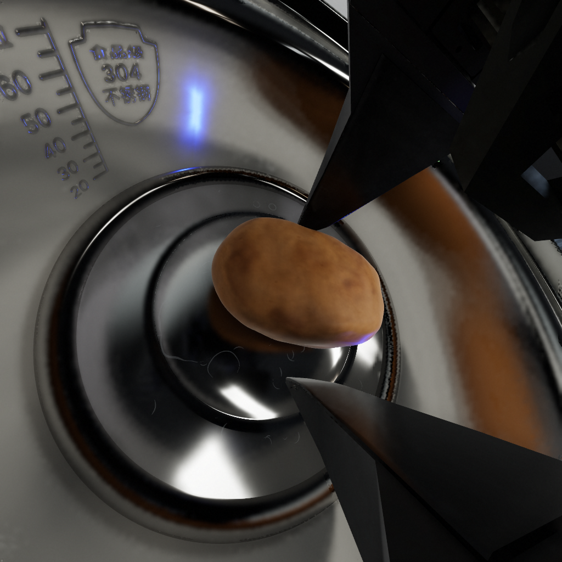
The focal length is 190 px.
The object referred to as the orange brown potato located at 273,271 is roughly 0.08 m long.
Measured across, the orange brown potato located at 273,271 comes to 0.05 m.
